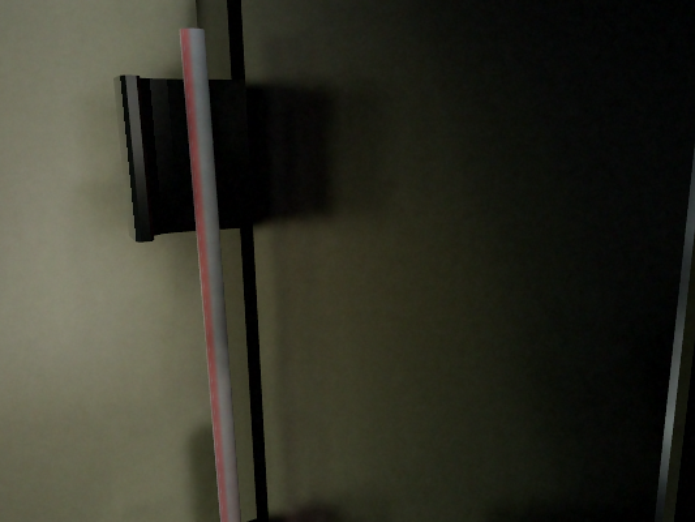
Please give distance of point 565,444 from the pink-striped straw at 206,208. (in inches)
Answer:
4.2
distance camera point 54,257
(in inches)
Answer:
6.9
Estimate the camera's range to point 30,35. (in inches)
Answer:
6.4
